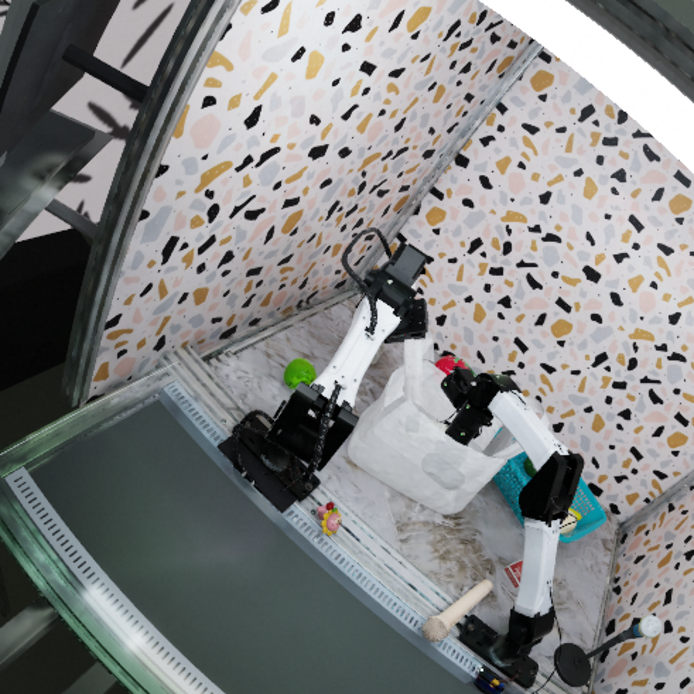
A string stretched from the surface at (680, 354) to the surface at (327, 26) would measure 124.3 cm.
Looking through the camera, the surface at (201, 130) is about 70.9 cm away.
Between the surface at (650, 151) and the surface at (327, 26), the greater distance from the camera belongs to the surface at (650, 151).
